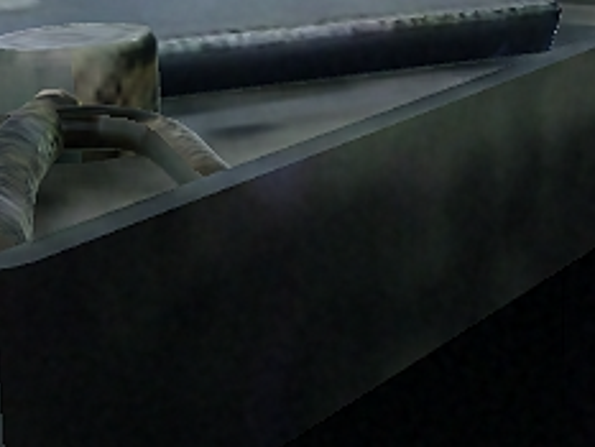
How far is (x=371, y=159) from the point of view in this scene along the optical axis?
212 millimetres

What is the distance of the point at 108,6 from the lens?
0.39 m

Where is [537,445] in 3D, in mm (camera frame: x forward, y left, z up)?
(614, -84, -77)

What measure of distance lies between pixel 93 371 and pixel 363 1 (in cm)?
25.5

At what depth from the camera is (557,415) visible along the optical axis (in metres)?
0.61

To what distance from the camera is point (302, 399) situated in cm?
20.4

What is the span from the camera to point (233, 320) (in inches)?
7.45

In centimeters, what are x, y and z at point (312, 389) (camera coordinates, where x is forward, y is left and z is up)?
(20.6, -0.2, -1.9)

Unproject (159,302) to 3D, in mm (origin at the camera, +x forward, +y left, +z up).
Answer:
(177, 14, -8)

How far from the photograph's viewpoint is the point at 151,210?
0.580 feet

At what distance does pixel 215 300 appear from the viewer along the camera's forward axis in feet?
0.61

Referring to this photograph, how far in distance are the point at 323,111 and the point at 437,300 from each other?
0.14 m

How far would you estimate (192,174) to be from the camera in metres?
0.27

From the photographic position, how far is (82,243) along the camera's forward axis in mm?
165
